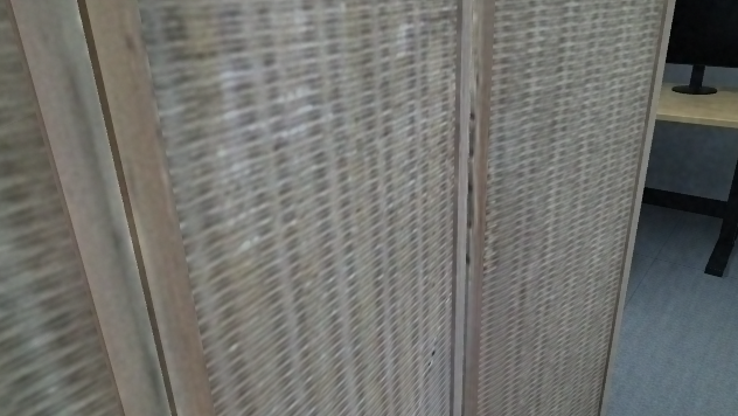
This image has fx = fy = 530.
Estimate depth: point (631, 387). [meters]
1.82
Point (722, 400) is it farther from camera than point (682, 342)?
No.
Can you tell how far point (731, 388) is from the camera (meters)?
1.79
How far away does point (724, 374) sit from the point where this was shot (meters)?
1.85
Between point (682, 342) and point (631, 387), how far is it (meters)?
0.37
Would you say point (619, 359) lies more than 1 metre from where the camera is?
Yes.
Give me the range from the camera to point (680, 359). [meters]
1.93
